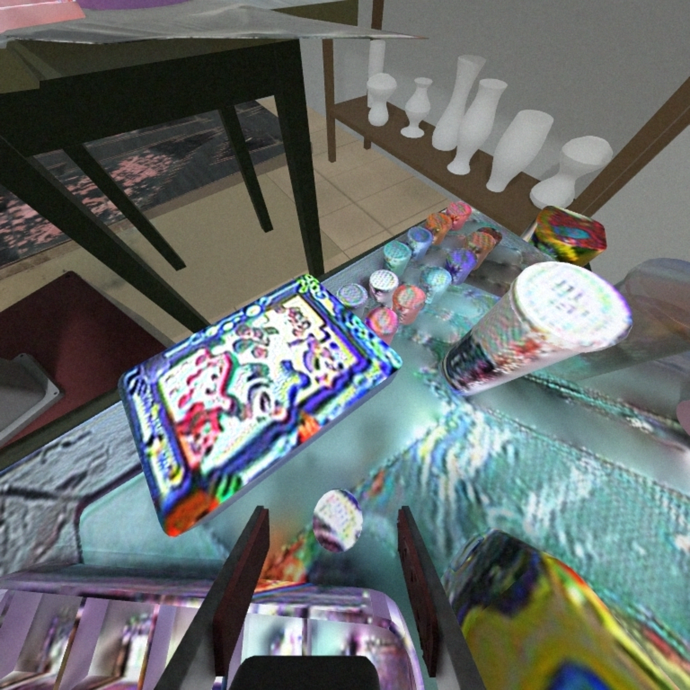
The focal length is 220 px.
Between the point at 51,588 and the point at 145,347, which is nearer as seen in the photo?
the point at 51,588

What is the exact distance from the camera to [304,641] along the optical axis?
12.3 centimetres

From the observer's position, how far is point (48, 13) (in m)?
0.226

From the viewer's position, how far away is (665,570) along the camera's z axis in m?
0.154

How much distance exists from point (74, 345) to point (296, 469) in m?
0.744

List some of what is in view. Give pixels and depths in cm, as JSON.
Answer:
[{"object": "blue rectangular box", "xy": [194, 414], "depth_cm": 16.8}, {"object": "white-capped paint bottle", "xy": [474, 358], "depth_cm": 15.8}]

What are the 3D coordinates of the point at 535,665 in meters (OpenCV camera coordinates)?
(0.087, 0.146, 0.098)

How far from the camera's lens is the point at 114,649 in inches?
5.26

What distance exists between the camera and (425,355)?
0.226m

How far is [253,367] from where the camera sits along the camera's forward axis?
183 millimetres

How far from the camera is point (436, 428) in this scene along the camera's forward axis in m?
0.195

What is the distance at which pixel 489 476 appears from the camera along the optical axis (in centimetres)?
17.9

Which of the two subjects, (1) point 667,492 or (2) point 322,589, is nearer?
(2) point 322,589

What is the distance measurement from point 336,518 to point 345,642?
73 mm

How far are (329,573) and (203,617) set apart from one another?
0.390ft

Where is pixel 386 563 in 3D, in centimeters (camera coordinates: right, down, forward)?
(3.0, 15.7, 15.5)
